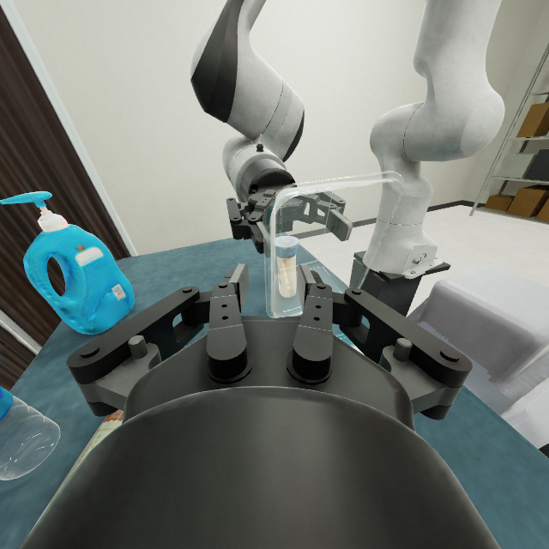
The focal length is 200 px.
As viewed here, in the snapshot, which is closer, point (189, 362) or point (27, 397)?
point (189, 362)

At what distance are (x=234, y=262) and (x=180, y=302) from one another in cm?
62.3

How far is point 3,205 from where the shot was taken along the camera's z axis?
1.950 feet

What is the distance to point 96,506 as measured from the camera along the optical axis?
2.1cm

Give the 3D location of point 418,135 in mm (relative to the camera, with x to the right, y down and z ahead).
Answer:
(291, -283, 404)

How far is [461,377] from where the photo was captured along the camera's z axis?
6.3cm

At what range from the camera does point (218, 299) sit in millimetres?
91

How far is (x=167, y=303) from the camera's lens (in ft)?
0.32

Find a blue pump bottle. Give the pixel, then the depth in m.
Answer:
[72, 249], 0.385 m

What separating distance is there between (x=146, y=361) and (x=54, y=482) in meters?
0.37

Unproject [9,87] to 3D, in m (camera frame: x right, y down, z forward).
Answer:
(-0.716, -0.507, 0.540)

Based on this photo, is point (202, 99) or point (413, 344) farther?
point (202, 99)

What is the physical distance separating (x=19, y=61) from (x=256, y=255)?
32.38 inches

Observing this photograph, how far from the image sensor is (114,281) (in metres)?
0.47

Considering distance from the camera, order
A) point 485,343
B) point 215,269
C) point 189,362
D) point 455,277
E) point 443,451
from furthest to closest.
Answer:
point 215,269 → point 455,277 → point 485,343 → point 443,451 → point 189,362

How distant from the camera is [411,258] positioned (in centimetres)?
54.4

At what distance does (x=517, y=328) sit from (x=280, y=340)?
556 mm

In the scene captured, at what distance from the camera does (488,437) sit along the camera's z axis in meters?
0.26
